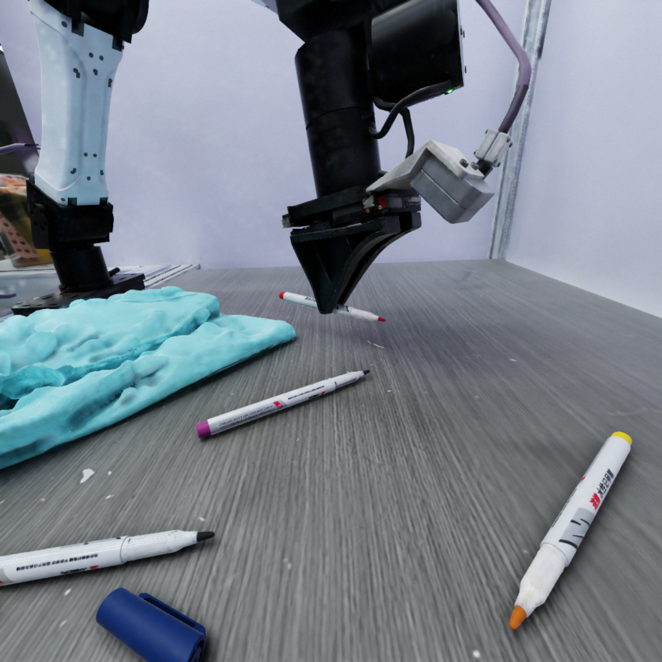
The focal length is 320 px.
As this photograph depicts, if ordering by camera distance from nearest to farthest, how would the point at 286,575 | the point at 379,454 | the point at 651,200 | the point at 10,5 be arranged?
the point at 286,575 → the point at 379,454 → the point at 651,200 → the point at 10,5

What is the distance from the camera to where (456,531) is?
141 millimetres

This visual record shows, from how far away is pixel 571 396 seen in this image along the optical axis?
22.8cm

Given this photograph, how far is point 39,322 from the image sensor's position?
11.91 inches

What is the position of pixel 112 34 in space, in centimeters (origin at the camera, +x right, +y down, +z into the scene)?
(-23.0, -31.1, 33.1)

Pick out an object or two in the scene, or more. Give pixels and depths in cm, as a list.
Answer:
- blue pen cap [158,631]: 10.2 cm
- white pen [89,551]: 12.9 cm
- turquoise cloth [61,397]: 19.6 cm

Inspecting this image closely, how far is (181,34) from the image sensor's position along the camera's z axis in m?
0.62

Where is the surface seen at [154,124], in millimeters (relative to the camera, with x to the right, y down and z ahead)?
(-377, -443, 675)

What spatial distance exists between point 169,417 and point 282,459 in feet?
0.32

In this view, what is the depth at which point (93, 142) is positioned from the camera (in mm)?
378

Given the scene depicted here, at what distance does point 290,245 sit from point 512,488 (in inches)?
27.70

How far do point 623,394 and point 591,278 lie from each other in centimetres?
36.3

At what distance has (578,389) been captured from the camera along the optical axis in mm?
236

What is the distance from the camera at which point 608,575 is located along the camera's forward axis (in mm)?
122

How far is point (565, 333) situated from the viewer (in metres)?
0.33

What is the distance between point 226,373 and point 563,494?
245mm

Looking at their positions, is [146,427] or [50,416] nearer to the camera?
[50,416]

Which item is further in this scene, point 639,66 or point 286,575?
point 639,66
